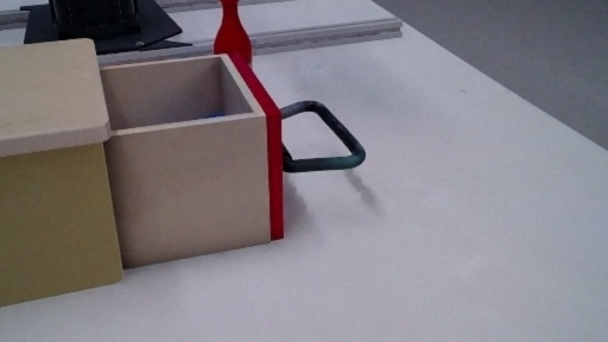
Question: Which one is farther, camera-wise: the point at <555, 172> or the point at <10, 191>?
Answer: the point at <555, 172>

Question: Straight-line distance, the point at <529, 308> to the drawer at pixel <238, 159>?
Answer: ~18.3 centimeters

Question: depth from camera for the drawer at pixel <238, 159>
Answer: ~38.7 centimeters

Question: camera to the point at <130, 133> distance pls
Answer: ~36.0 centimeters

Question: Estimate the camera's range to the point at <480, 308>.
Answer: ~36.7 centimeters

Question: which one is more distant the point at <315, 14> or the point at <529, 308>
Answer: the point at <315, 14>

